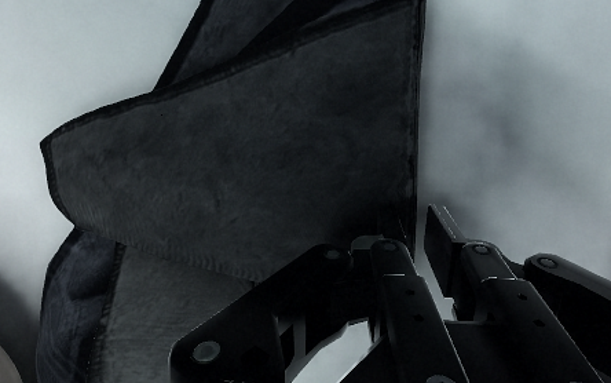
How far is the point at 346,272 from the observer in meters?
0.11

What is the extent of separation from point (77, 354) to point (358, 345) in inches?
5.04

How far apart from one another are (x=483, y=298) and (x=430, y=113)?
0.11 metres

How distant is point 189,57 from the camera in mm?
197

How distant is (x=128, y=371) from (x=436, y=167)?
0.17 metres

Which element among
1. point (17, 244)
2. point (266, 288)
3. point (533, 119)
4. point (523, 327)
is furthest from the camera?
point (17, 244)

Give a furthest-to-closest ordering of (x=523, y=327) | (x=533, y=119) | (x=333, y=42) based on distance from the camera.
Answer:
(x=533, y=119)
(x=333, y=42)
(x=523, y=327)

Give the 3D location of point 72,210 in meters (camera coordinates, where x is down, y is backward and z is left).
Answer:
(0.007, -0.178, 0.101)

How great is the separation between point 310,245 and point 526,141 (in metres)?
0.12

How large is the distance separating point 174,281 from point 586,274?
16.1 cm

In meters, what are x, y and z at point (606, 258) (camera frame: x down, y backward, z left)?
(0.032, -0.176, -0.146)

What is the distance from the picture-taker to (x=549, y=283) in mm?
106

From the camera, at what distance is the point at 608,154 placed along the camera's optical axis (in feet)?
0.57

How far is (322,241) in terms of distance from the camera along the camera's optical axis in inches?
6.52

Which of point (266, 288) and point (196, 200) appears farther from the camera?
point (196, 200)

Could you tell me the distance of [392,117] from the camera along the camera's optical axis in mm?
162

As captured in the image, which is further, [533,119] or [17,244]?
[17,244]

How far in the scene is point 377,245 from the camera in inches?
4.75

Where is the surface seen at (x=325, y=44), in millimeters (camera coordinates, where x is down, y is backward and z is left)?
(-62, -156, -9)

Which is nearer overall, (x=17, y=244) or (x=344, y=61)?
(x=344, y=61)

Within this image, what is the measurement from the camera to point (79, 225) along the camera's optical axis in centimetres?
18.0

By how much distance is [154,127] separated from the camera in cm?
17.2

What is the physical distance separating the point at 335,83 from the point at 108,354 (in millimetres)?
151
